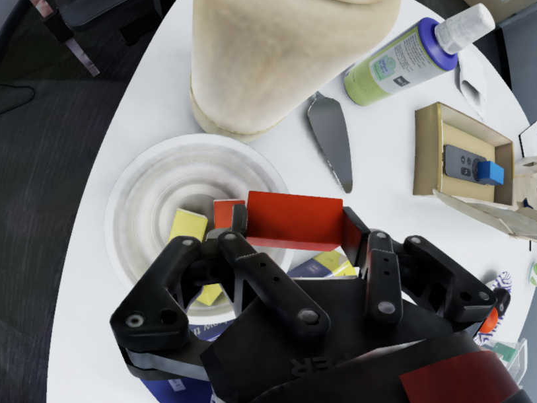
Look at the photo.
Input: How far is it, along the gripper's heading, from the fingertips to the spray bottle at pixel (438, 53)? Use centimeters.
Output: 3.3
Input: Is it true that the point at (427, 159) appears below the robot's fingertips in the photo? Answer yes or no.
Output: No
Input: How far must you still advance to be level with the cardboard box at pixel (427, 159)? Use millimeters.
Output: 129
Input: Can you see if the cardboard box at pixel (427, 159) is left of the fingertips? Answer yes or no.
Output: No
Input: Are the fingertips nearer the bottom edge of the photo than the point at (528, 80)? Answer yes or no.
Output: Yes
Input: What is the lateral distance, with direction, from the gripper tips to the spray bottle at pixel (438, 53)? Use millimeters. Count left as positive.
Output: -129
